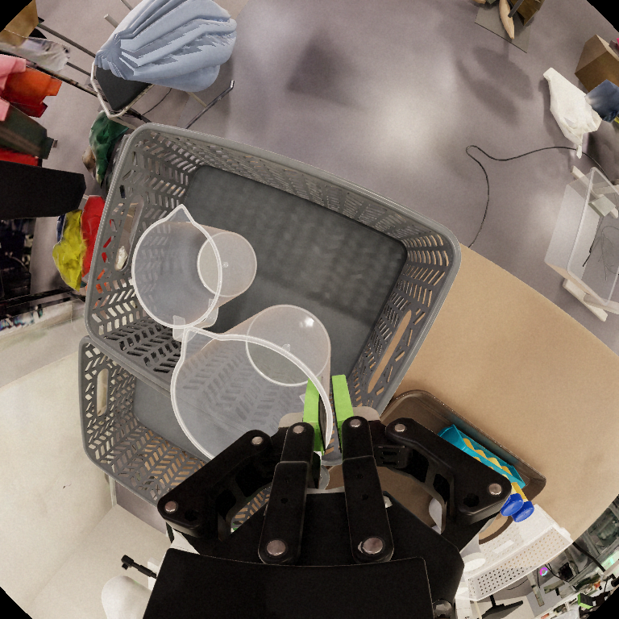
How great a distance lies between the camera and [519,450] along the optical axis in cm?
34.0

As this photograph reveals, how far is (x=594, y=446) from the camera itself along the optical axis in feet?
1.05

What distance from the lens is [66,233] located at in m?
1.05

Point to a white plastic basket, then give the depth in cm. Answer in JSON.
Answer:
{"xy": [510, 547], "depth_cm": 32.4}

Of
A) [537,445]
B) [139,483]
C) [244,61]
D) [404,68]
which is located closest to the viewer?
[139,483]

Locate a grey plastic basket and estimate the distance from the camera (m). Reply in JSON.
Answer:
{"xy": [316, 253], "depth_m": 0.318}

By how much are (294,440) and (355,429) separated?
26 mm

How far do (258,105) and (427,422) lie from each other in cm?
138.0

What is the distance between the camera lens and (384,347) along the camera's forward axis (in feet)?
0.85

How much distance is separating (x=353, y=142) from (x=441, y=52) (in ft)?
2.42

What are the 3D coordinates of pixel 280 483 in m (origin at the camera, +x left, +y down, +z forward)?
(0.010, 0.061, 0.087)

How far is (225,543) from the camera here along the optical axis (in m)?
0.07

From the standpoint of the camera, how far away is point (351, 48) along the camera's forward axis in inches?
37.71

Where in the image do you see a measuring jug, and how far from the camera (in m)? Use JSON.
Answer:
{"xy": [164, 255], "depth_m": 0.267}

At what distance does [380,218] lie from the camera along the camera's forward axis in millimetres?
232

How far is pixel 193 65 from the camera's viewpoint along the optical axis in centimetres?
41.6

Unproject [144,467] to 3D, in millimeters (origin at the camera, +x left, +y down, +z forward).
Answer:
(250, 240, 337)

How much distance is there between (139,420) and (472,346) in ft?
1.74

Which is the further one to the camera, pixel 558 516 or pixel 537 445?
pixel 558 516

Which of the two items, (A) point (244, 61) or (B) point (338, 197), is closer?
(B) point (338, 197)
